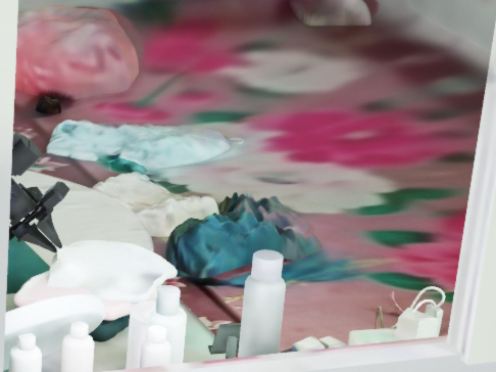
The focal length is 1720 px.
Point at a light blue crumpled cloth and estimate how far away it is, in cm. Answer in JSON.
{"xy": [201, 143], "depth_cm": 451.3}
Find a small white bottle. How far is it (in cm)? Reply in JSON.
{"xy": [80, 363], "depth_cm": 288.7}
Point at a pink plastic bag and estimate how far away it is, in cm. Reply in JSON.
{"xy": [78, 51], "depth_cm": 498.7}
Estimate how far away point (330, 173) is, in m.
4.495
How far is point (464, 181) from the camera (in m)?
4.498
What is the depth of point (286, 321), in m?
3.582
